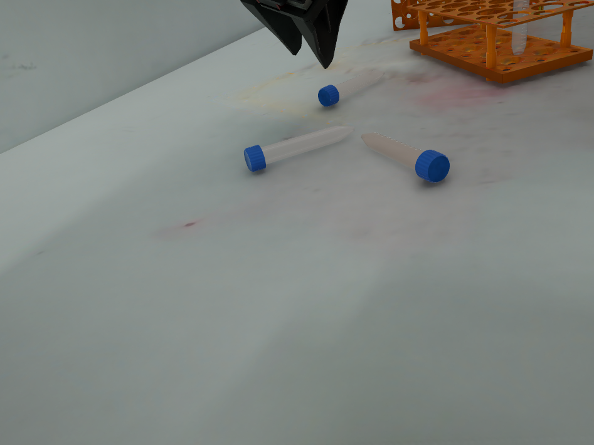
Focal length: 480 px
Q: I'm trying to figure out if the spot at column 268, row 6 or the spot at column 491, row 15 is closer to the camera. Which?
A: the spot at column 268, row 6
Q: camera to the spot at column 498, row 61 distance pls
Give it in cm. Round it.
A: Approximately 50 cm.
Q: what depth is the orange rack near column 529, row 64 at
Give it in cm. Round it.
A: Its depth is about 47 cm.
Q: Seen from the camera, which is farther off, the spot at column 481, row 16 or the spot at column 440, row 160?
A: The spot at column 481, row 16, by depth.
Q: Camera-to-spot at column 434, row 11 range in cm? Round it.
A: About 56 cm.
